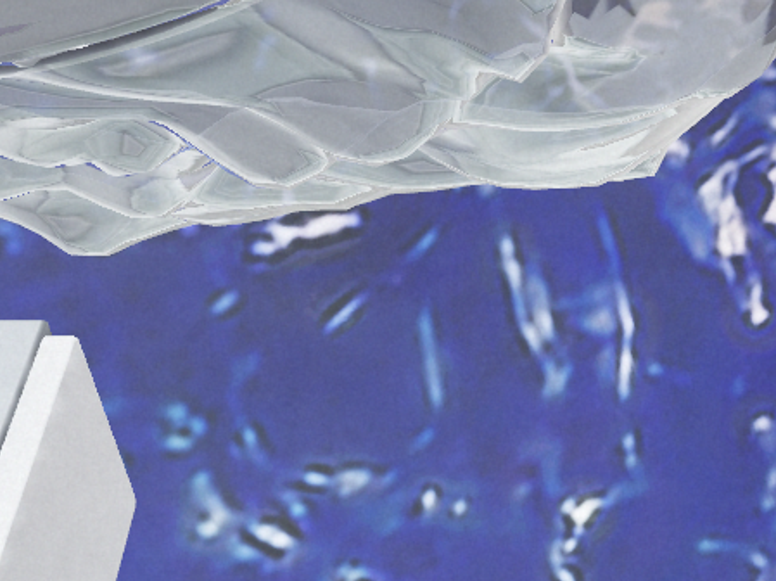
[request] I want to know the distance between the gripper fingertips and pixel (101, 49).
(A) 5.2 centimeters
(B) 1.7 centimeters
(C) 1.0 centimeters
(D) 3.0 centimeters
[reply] (A) 5.2 centimeters
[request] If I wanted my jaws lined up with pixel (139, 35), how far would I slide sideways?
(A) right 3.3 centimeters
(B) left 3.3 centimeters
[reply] (B) left 3.3 centimeters
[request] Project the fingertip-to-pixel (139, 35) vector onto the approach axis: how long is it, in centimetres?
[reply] 1.8 centimeters
